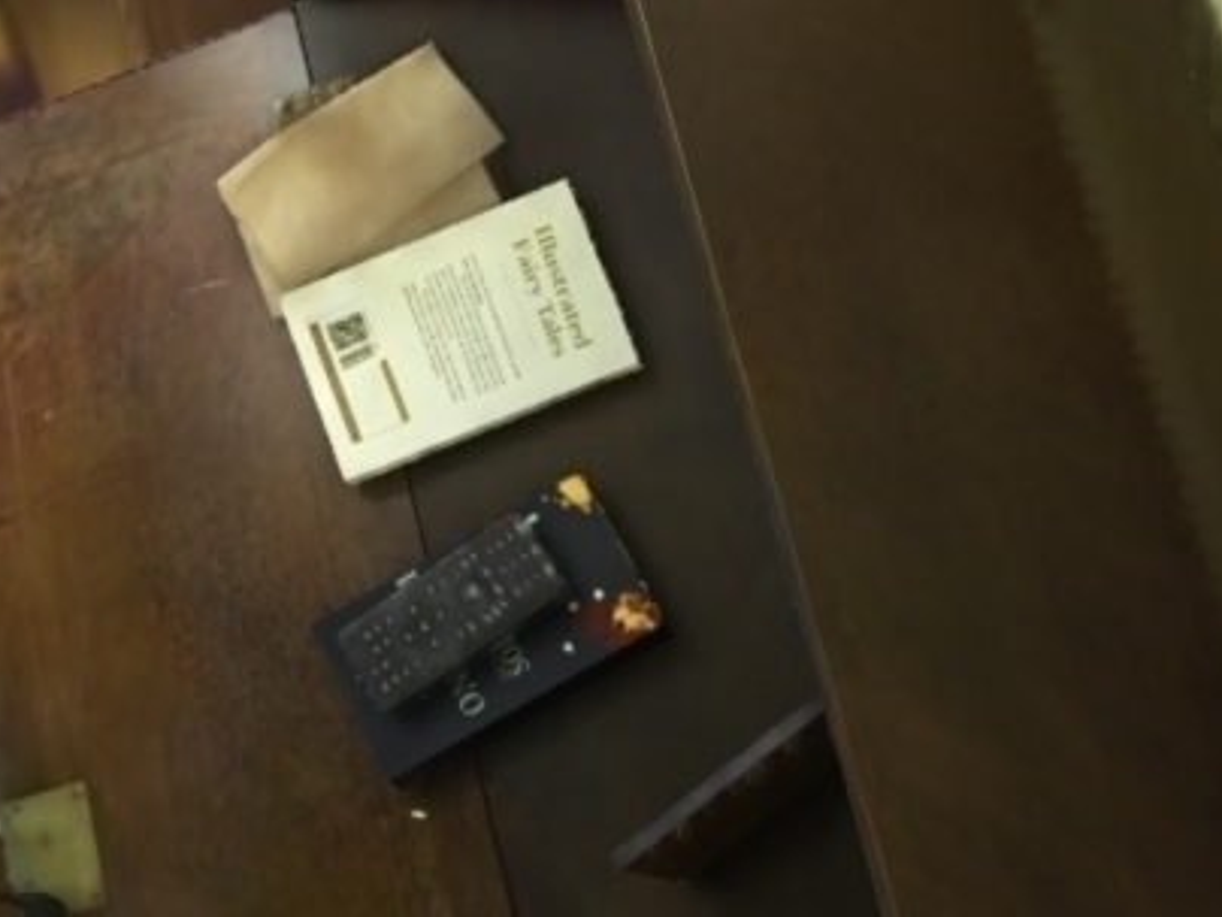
**I'm curious how long the remote control near <403, 649> is.
[1] 30 centimetres
[2] 3 centimetres
[3] 6 centimetres
[4] 14 centimetres**
4

**Can you estimate how wide the remote control near <403, 649> actually is?
[1] 6 centimetres
[2] 3 centimetres
[3] 2 centimetres
[4] 11 centimetres**
1

